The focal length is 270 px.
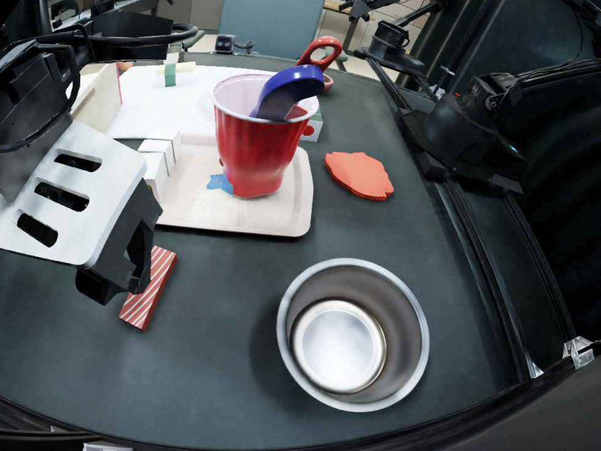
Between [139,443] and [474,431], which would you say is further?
[474,431]

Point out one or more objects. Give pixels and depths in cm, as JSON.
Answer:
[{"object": "metal bowl", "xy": [364, 310], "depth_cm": 24.4}, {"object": "white block", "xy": [157, 147], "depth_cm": 26.9}]

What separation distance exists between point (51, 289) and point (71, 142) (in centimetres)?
20.6

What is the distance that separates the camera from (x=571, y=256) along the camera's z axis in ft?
0.933

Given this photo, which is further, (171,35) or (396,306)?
(396,306)

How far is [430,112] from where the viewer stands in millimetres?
420

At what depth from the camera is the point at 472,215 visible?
34.8cm

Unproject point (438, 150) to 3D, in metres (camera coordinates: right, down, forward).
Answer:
(0.228, -0.130, 0.406)

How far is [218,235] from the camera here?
0.266 meters

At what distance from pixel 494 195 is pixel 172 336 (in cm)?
56.8

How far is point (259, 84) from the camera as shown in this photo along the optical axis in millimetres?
263

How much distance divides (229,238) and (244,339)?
0.101 m

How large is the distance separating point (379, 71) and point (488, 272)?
62.3 cm

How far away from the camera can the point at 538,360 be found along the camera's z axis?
23.4 centimetres

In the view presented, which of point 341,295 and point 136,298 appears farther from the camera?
point 341,295

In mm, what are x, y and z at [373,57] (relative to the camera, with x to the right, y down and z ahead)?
(212, -532, 726)

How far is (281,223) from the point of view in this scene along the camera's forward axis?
287 millimetres

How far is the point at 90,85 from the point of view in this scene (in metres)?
0.218
